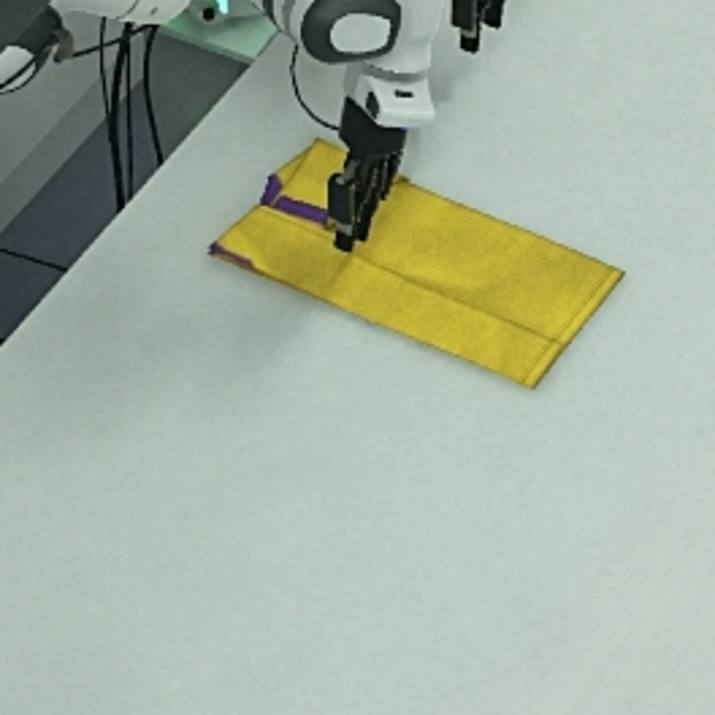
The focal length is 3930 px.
(1) distance from camera to the shirt seen at (478,288)? Report lengths in meters.
Solution: Around 4.42 metres.
(2) Range to the spot at (88,272)? Report lengths in meters.
Solution: Around 4.45 metres.
(3) Given 5.7 metres, is the spot at (320,597) nearer the camera than that?
Solution: Yes.
(4) quick q: the spot at (223,296) under 3 metres from the cam?
Solution: No.
(5) In three-dimensional space, how far apart are the spot at (250,147) and the spot at (329,583)? Report lengths in meters.
Solution: Around 0.65 metres.
